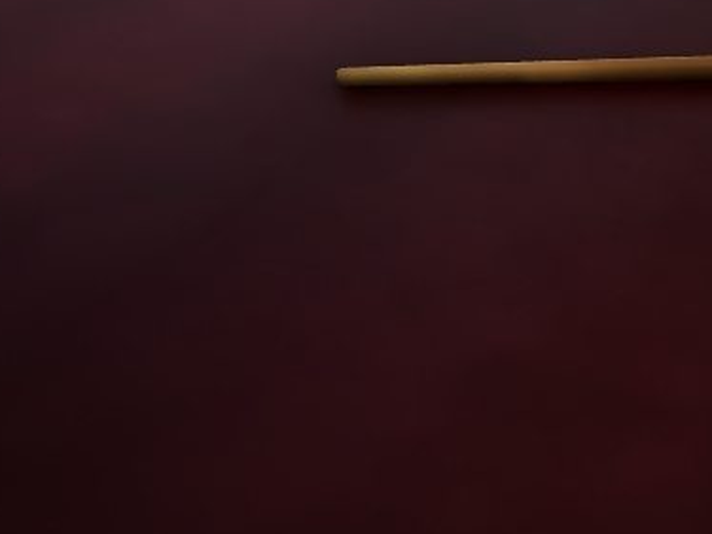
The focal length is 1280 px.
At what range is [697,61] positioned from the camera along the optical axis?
1.017 ft

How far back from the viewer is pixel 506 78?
0.313m

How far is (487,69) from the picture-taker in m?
0.312

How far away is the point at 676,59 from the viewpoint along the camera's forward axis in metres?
0.311

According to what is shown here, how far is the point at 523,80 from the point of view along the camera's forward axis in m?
0.313

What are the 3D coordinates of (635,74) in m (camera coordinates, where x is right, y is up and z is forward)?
(0.069, 0.048, 0.311)

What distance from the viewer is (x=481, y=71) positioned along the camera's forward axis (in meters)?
0.312

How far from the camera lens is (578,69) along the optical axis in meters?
0.311

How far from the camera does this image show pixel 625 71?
31.1 centimetres

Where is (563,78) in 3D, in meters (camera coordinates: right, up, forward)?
(0.051, 0.047, 0.312)

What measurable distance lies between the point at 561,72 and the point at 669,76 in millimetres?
27

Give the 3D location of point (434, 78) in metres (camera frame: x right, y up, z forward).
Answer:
(0.019, 0.046, 0.313)

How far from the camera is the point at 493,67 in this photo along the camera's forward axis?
1.025 ft

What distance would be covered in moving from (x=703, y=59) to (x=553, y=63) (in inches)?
1.47
